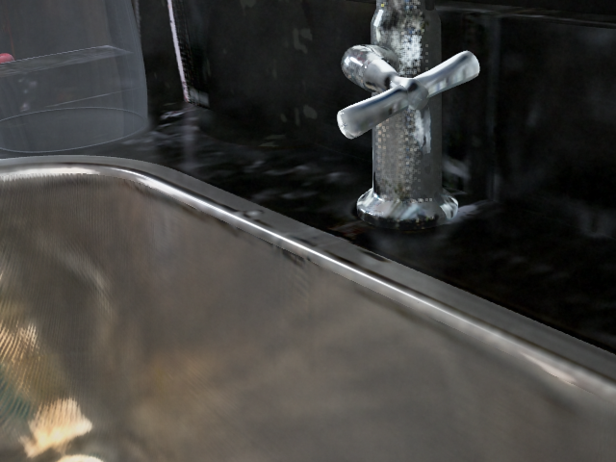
What distance separates the silver tap handle at (447,76) from the camera, in m?

0.299

Is the distance from the camera to pixel (457,432) smaller than the distance from the camera to pixel (289,129)? Write 1 for yes and 0 for no.

1

What's the distance from my viewpoint to pixel (306,184), in m?

0.407

Nearer to camera: pixel (24,448), or pixel (556,188)?

pixel (556,188)

